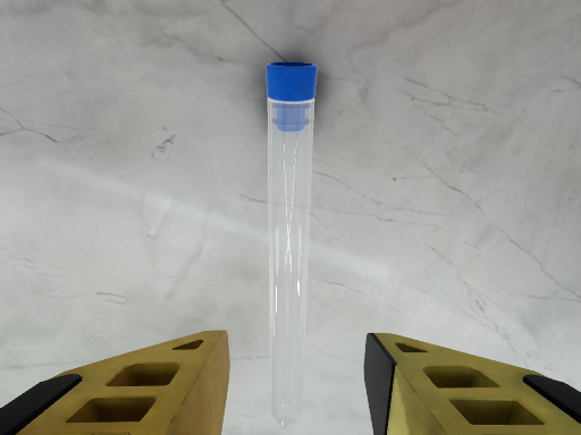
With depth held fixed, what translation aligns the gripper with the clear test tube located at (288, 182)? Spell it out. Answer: left zero centimetres, up three centimetres
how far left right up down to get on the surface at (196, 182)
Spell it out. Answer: left four centimetres, up two centimetres
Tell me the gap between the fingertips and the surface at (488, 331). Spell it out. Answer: twelve centimetres
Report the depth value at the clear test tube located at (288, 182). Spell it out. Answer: thirteen centimetres
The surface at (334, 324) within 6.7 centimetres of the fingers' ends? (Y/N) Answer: N
